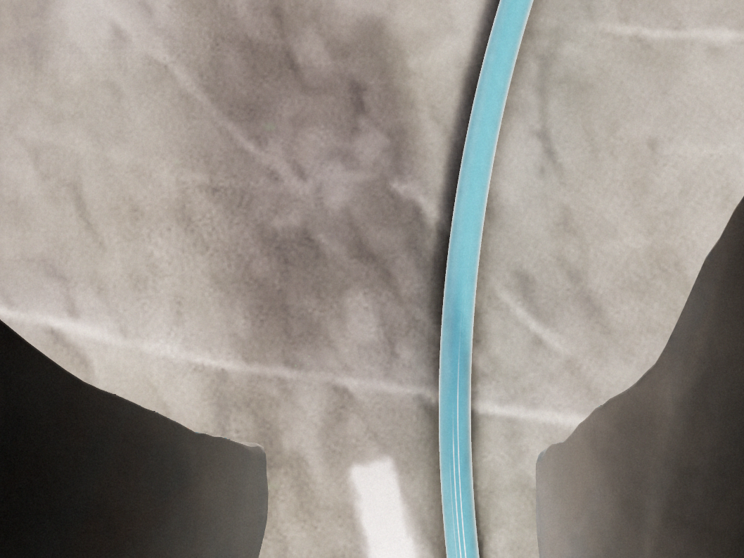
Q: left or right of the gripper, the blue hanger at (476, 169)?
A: Right.
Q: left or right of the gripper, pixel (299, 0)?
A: Left.
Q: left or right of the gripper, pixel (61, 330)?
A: Left.
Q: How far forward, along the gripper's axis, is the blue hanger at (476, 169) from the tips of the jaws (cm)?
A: Approx. 4.8 cm.
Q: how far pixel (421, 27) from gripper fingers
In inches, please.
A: Approx. 3.4 in.
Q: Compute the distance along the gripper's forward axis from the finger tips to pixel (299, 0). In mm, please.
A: Approx. 76 mm.
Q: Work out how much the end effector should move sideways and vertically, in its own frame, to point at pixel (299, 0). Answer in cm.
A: Left: 2.2 cm and up: 5.0 cm.
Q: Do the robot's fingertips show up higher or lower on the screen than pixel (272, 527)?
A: Higher.
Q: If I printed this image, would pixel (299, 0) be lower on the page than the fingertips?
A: No.
